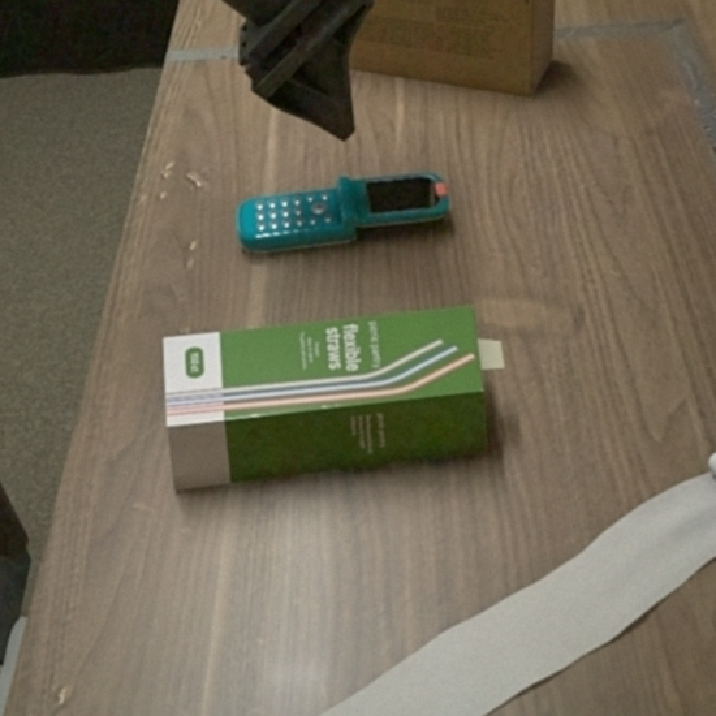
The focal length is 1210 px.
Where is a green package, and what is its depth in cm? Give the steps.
Location: (244, 414)
Endpoints: (166, 414), (482, 380)
Size in the image = √((482 − 166)² + (414 − 380)²) = 318 px
Actual size ≈ 18.3 cm
Depth = focal length × actual size / size in the image = 1210 × 18.3 / 318 = 69.6 cm
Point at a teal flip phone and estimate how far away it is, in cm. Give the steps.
Location: (262, 223)
Endpoints: (238, 235), (445, 184)
Size in the image = √((445 − 238)² + (235 − 184)²) = 213 px
Actual size ≈ 15.6 cm
Depth = focal length × actual size / size in the image = 1210 × 15.6 / 213 = 88.6 cm
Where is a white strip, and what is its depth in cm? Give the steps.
Location: (715, 518)
Endpoints: (493, 606), (541, 679)
Size in the image = √((541 − 493)² + (679 − 606)²) = 87 px
Actual size ≈ 4.7 cm
Depth = focal length × actual size / size in the image = 1210 × 4.7 / 87 = 65.4 cm
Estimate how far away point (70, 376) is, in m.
2.030
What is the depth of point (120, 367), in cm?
81.3
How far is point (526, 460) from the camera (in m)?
0.717
